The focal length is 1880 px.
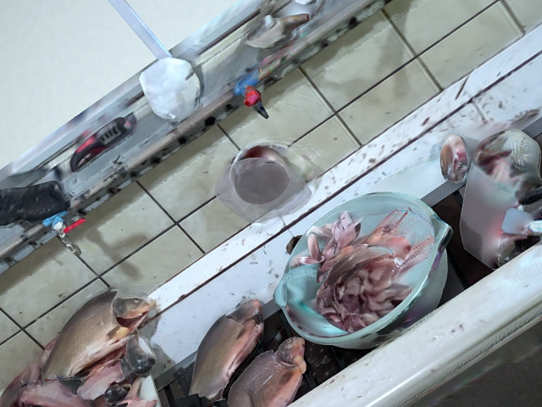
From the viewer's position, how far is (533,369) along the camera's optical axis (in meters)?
4.422

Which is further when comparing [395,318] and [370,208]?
[370,208]

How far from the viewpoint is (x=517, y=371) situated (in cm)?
441.3

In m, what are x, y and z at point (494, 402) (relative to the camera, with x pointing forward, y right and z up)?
(4.456, 0.530, -0.469)

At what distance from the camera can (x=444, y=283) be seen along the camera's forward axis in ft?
14.761

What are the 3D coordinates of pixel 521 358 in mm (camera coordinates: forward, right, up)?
(4388, 583, -360)

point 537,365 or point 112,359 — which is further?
point 112,359

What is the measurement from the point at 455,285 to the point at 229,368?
628 mm

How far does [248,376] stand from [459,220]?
0.653 metres

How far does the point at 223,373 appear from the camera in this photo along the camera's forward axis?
478.2cm

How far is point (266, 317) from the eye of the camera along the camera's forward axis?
15.976 feet

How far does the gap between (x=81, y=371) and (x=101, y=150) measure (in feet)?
1.994

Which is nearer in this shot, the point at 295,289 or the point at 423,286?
the point at 423,286

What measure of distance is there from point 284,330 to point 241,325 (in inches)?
4.71

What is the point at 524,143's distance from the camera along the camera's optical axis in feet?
15.321

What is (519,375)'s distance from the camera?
4422 mm

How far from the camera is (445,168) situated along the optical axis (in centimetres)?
477.0
